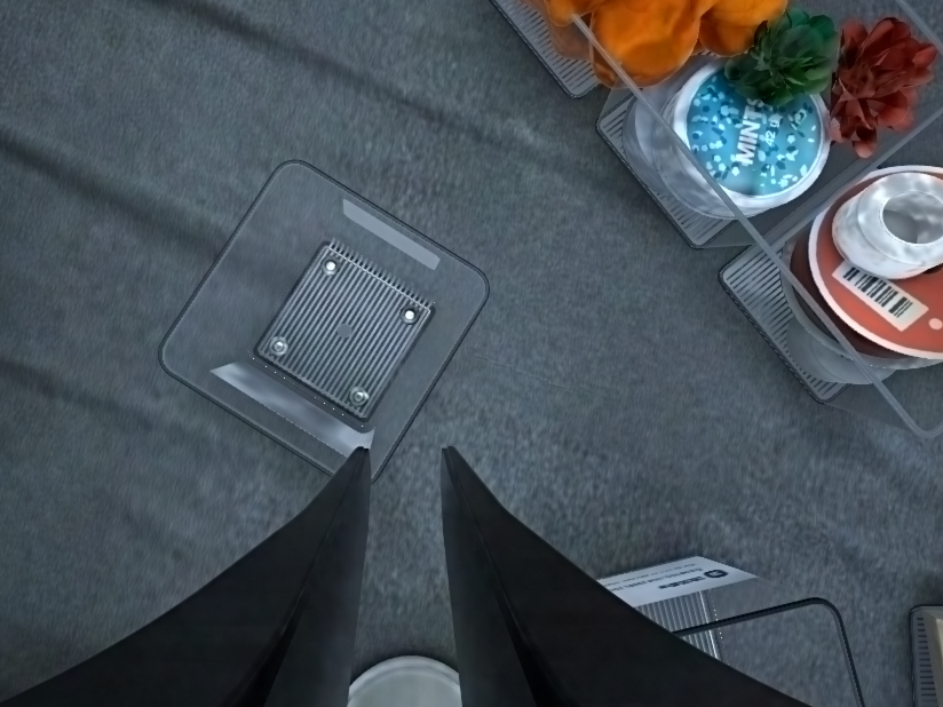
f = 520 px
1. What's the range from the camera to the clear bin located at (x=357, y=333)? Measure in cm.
28.4cm
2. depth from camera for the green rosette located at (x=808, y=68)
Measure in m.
0.246m
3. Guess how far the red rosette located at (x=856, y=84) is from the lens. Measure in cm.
24.7cm
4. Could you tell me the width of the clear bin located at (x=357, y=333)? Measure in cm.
10.3cm
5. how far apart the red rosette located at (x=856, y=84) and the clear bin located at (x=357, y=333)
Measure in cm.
27.2cm
